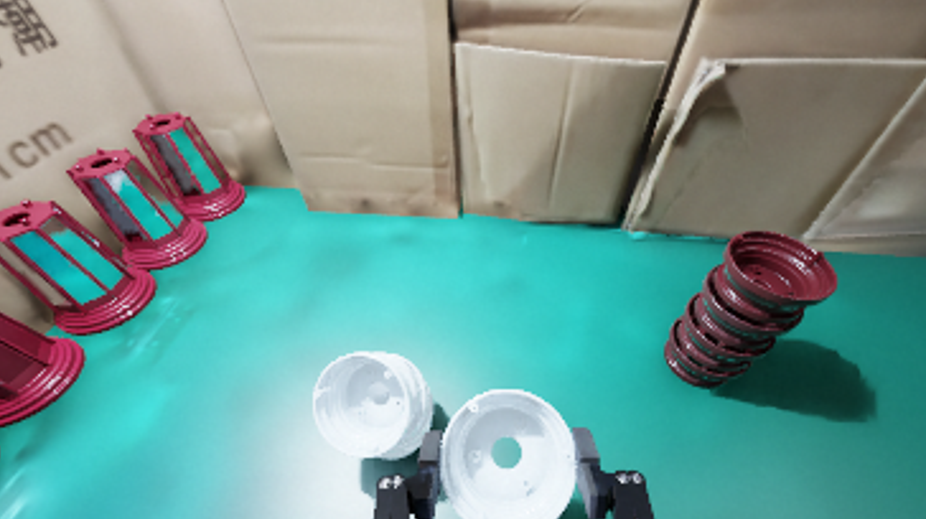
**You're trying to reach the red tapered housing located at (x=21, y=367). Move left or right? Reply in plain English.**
From what I can see, left.

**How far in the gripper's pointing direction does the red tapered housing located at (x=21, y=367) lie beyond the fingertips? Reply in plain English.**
Around 0.099 meters to go.

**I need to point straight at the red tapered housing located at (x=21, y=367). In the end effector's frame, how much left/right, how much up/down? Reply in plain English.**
It's 0.347 meters left and 0.020 meters down.

